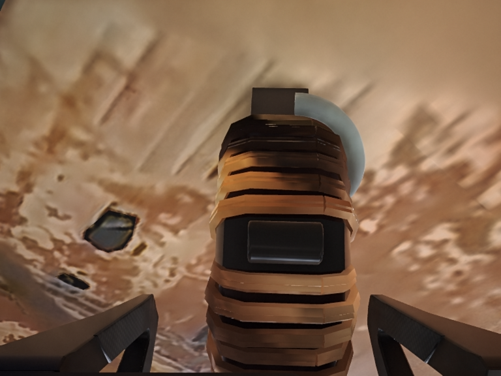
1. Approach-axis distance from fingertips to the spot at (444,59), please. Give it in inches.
about 2.3in
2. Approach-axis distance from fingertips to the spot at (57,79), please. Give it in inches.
about 2.7in
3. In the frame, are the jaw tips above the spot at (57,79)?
no
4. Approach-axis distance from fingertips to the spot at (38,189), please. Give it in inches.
about 3.5in
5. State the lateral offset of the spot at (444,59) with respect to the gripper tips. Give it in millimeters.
right by 80mm
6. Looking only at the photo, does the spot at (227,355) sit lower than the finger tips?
yes
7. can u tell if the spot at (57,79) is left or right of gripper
left
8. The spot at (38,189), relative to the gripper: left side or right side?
left
